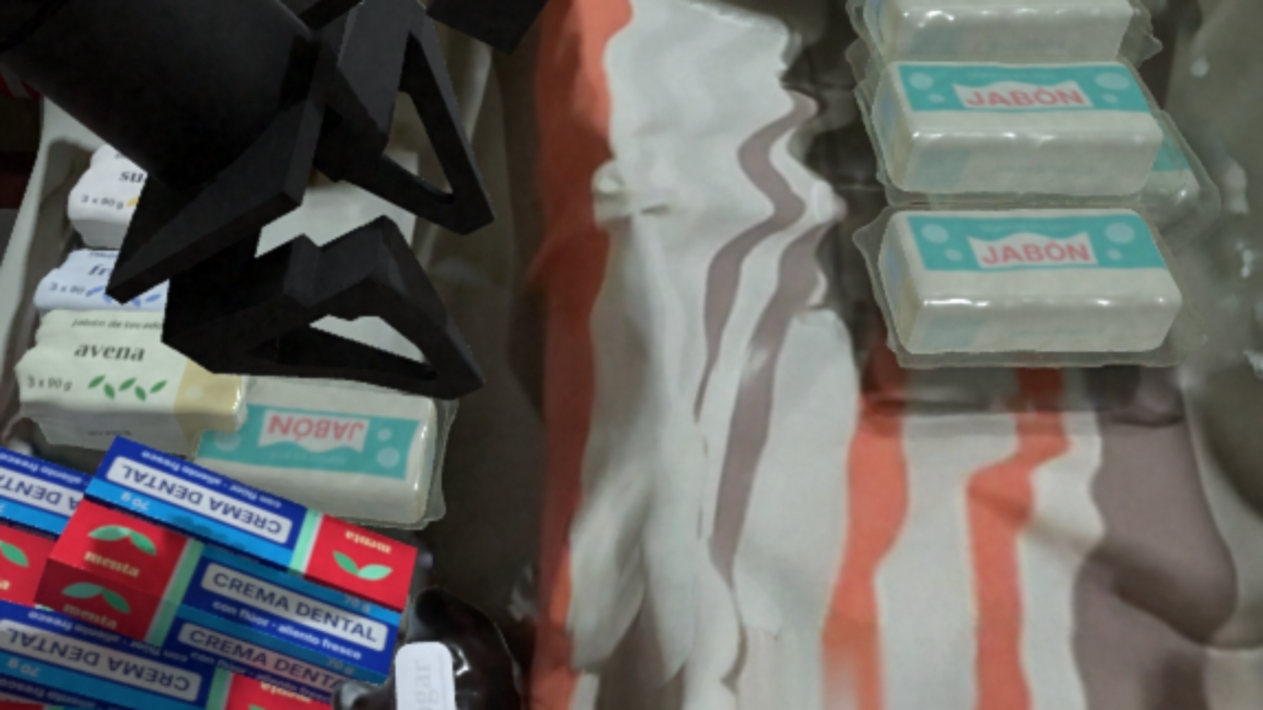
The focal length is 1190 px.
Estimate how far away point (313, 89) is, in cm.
29.4
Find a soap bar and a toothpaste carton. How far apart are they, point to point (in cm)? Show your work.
Soap bar: pixel (1097, 159), depth ≈ 46.1 cm
Toothpaste carton: pixel (227, 616), depth ≈ 47.4 cm
Difference across the image ≈ 38.6 cm
Depth difference = 47.4 - 46.1 = 1.3 cm
Distance = sqrt(difference across the image^2 + depth difference^2) = sqrt(38.6^2 + 1.3^2) = 38.6 cm
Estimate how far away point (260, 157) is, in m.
0.288
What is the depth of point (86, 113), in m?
0.286
